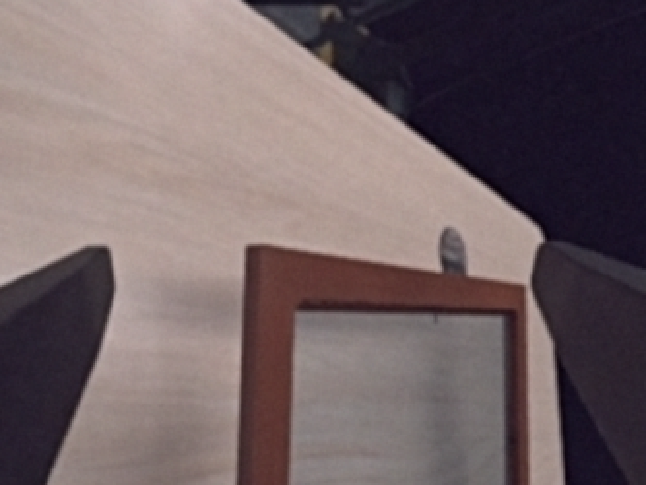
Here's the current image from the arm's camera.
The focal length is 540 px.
> Compute the depth of the spot at pixel <142, 78> in camera coordinates. No need to be exact. Reply in plain English.
The spot at pixel <142, 78> sits 23 cm from the camera.
> How far from the camera would you say the spot at pixel <245, 357> is? No need to be exact. Reply in plain English.
Measured from the camera, the spot at pixel <245, 357> is 18 cm away.
> i need the depth for the spot at pixel <22, 113>
No need to be exact. Reply in plain English.
The spot at pixel <22, 113> sits 18 cm from the camera.
> Is the spot at pixel <121, 381> more in the foreground than the spot at pixel <280, 39>? Return a boolean.
True
> Pick the nearer of the spot at pixel <136, 117> and the spot at pixel <39, 109>. Reply in plain English.
For the spot at pixel <136, 117> versus the spot at pixel <39, 109>, closer to the camera is the spot at pixel <39, 109>.
